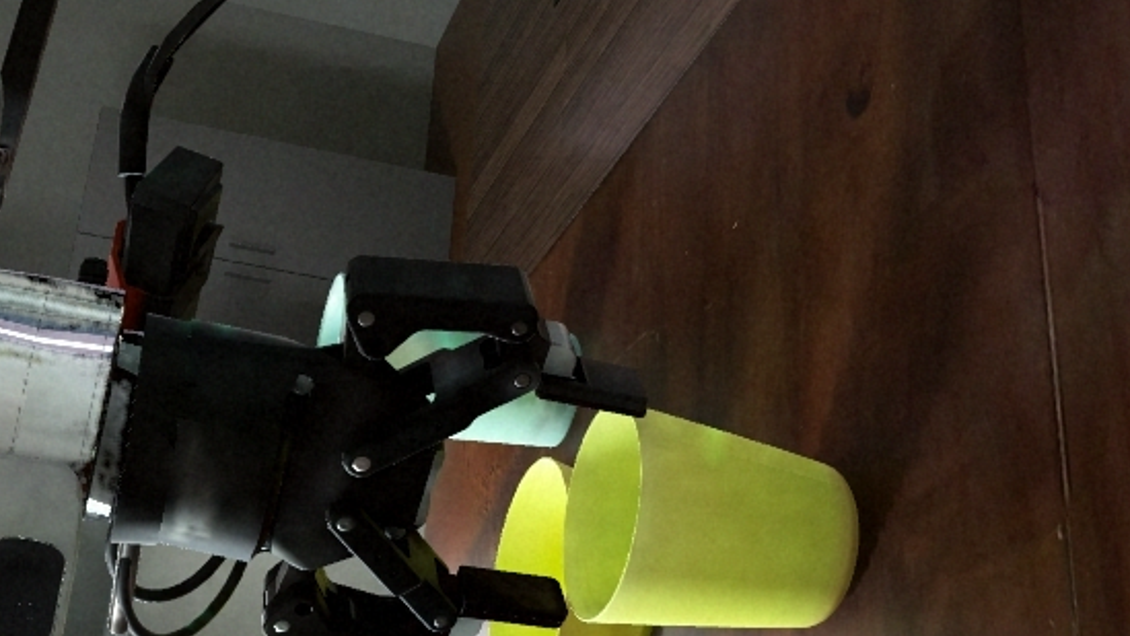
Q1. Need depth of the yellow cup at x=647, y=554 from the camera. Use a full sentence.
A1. The range from the camera to the yellow cup at x=647, y=554 is 19.1 inches.

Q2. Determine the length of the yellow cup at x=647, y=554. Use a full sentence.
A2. Measured along its longest side, the yellow cup at x=647, y=554 is about 4.1 inches.

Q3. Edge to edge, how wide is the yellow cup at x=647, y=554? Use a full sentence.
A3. In reality, the yellow cup at x=647, y=554 is 2.6 inches wide.

